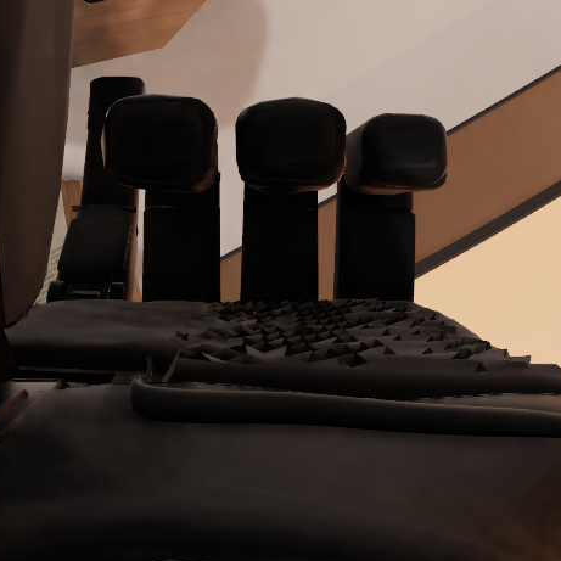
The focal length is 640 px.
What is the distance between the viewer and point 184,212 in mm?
131

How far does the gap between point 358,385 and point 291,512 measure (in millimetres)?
34

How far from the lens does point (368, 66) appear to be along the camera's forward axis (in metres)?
0.30

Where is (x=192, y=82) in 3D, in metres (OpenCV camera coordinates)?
(-0.039, -0.088, 0.272)

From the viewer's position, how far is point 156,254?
0.13 metres

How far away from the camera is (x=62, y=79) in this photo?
0.06m

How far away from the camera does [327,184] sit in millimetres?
96

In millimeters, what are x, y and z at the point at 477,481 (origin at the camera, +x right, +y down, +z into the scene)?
(11, 11, 34)

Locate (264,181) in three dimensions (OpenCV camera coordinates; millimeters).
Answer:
(-2, -15, 94)

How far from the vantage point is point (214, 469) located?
29mm

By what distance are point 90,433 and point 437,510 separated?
18 mm

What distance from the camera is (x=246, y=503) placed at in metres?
0.03

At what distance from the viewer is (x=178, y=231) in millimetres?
131

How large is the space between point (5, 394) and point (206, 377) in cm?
2.3

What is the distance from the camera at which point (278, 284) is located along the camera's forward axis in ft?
0.44
